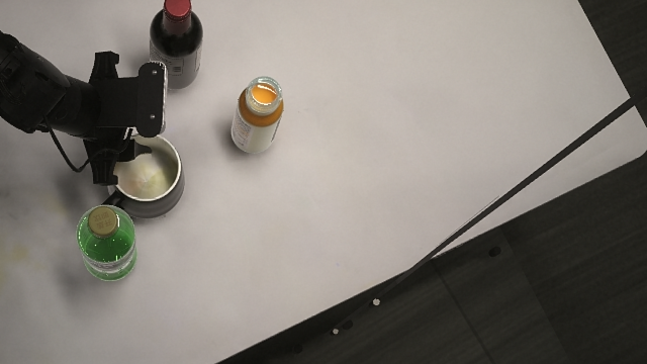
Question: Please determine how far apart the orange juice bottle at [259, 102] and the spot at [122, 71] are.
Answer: 0.26 m

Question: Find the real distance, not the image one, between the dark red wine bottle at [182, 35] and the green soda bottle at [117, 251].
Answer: 0.25 m

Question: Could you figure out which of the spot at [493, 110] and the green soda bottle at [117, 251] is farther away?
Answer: the spot at [493, 110]

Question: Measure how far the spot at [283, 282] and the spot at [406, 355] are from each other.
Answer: 0.80 m

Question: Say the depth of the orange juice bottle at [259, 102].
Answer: 1.41 m

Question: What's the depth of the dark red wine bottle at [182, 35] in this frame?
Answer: 1.43 m

